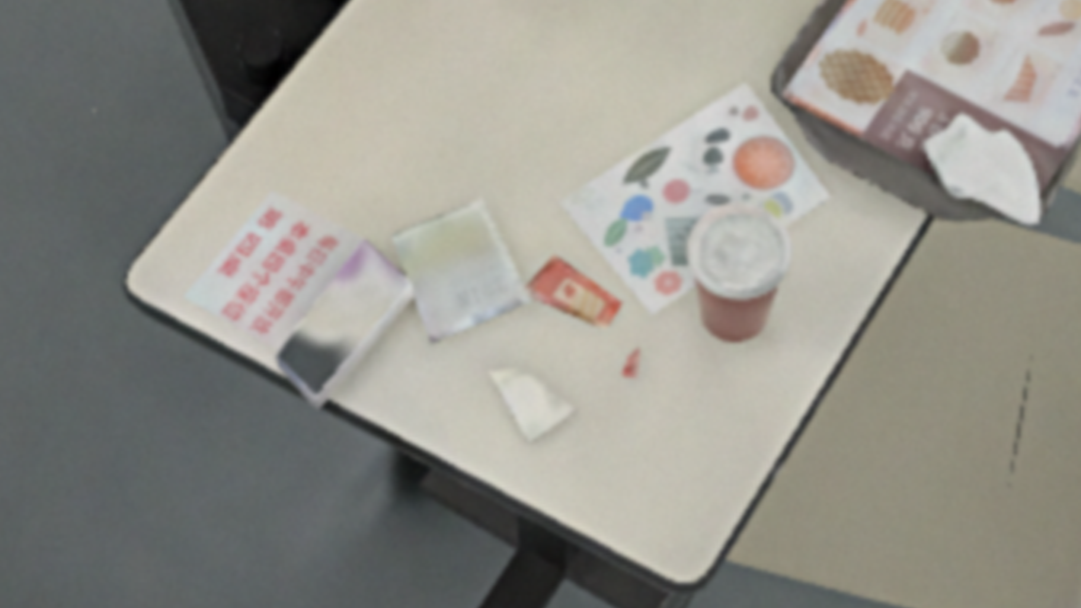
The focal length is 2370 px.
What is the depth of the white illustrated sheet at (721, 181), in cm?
228.2
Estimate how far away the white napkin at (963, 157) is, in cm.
223.5
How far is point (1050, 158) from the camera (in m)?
2.240
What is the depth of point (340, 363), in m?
2.056
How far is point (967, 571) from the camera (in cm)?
235.2
